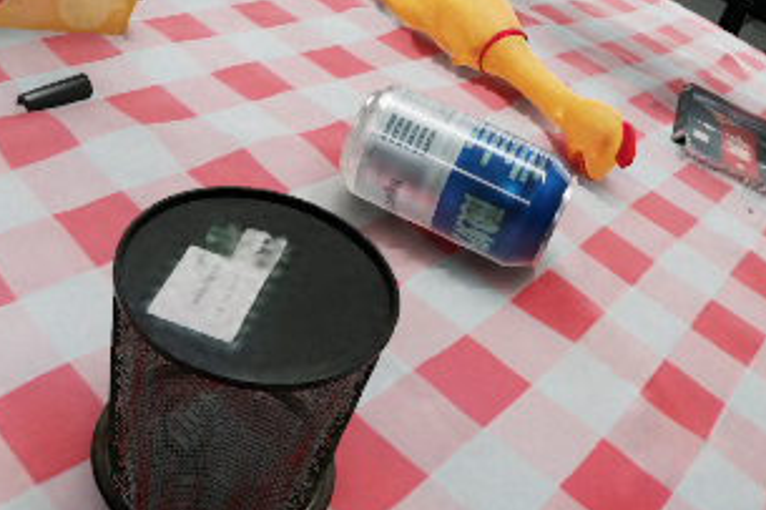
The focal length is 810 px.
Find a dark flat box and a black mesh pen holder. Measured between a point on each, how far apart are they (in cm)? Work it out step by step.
Dark flat box: at (706, 136), depth ≈ 63.0 cm
Black mesh pen holder: at (214, 438), depth ≈ 20.7 cm
Gap across the image ≈ 31.9 cm
Depth gap = 63.0 - 20.7 = 42.3 cm
Straight-line distance = √(gap across the image² + depth gap²) = √(31.9² + 42.3²) = 53.0 cm
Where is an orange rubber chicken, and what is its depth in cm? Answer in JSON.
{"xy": [470, 23], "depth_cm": 59.1}
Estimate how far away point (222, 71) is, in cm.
50.7
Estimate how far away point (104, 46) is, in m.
0.49
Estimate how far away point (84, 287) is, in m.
0.32
